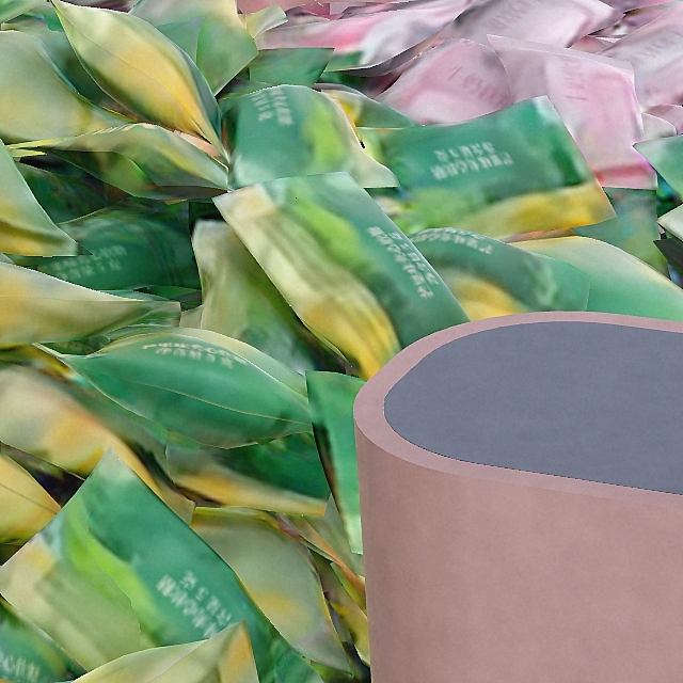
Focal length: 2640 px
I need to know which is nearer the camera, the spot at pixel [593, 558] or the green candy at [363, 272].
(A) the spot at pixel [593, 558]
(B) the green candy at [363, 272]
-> A
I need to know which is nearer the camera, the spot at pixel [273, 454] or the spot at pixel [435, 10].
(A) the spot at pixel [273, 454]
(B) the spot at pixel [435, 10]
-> A
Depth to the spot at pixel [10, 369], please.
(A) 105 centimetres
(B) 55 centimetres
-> B
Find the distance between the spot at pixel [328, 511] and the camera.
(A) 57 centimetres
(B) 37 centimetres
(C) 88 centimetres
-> A
